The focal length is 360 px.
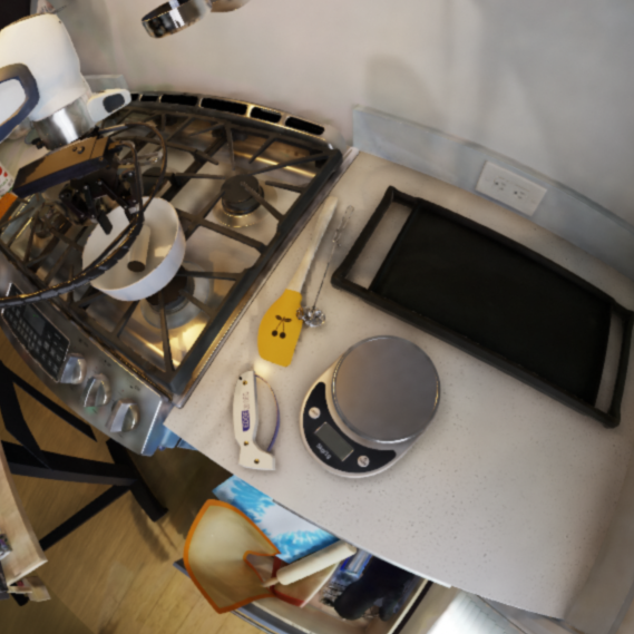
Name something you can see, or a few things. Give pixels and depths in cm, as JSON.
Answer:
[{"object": "black tray", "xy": [520, 335], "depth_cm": 48.5}, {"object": "silver kitchen scale", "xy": [389, 383], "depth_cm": 45.1}]

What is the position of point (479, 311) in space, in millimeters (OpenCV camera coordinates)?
(246, -9, 505)

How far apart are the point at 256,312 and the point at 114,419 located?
272mm

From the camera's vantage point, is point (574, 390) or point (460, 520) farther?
point (574, 390)

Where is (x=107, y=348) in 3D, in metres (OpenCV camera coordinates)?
(-0.349, 0.052, 0.528)

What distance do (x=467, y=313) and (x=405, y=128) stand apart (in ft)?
1.152

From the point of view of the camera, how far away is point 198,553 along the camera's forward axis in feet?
2.822

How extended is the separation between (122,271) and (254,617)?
95.4cm

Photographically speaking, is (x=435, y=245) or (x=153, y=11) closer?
(x=153, y=11)

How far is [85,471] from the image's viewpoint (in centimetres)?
86.3

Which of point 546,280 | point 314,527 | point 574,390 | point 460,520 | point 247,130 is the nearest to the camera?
point 460,520

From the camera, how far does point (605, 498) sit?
384 mm

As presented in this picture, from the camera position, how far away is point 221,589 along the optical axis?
31.17 inches

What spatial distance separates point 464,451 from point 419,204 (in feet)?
1.334

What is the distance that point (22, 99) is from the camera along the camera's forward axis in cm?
24.4

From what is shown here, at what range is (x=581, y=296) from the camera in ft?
1.648

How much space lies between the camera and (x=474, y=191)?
619 mm

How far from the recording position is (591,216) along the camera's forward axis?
1.622ft
